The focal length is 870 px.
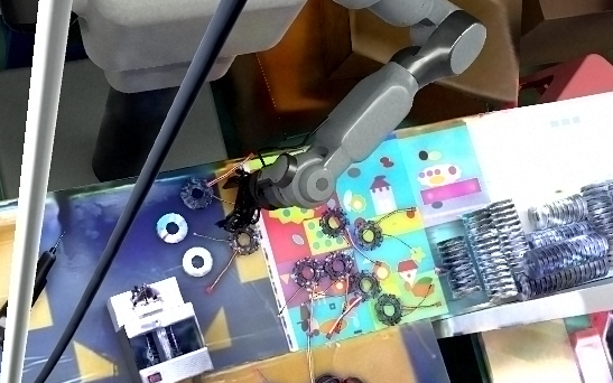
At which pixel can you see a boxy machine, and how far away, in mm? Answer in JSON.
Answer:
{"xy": [142, 314], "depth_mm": 1529}

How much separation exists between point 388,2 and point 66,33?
114.2 cm

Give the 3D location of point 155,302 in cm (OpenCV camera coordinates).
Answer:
(-27.1, 20.0, 154.1)

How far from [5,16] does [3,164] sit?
104.7 centimetres

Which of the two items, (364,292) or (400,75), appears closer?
(400,75)

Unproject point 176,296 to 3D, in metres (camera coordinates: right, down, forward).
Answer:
(-0.238, 0.192, 1.580)

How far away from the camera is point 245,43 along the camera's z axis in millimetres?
1258

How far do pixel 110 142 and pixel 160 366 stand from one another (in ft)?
1.832

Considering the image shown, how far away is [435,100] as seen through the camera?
2.322 metres

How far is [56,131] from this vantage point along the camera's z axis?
211.7 cm

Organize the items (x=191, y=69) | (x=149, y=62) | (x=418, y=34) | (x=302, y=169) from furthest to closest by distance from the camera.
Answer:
(x=418, y=34) → (x=302, y=169) → (x=149, y=62) → (x=191, y=69)

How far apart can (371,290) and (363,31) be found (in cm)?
65.3

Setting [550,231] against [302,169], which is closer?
[302,169]

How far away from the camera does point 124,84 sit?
1.366m

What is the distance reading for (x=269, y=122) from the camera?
7.350 ft

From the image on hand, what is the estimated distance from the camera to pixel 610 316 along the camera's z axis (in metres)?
1.867

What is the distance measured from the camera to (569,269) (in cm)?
186.6

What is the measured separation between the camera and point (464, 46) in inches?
58.13
